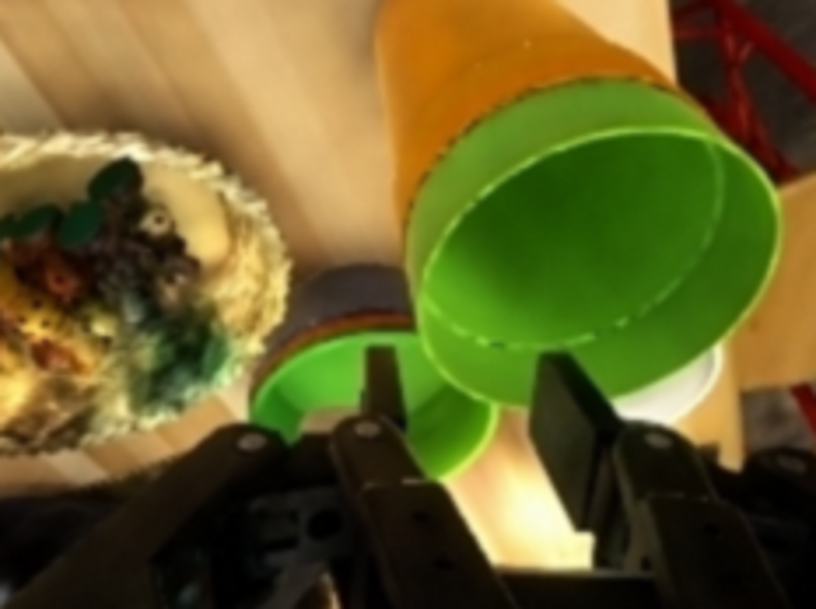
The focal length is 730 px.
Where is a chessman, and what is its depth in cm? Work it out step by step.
Position in the image: (113, 176)
Endpoints: (102, 170), (203, 267)
Size in the image = sqrt((203 - 102)^2 + (267 - 170)^2) = 140 px
Actual size ≈ 6.8 cm
Distance = focal length * actual size / size in the image = 730 * 6.8 / 140 = 35.5 cm
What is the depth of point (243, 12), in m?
0.301
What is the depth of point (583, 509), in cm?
13.2
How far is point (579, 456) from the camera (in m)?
0.134
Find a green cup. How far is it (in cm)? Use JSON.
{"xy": [646, 257], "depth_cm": 22.3}
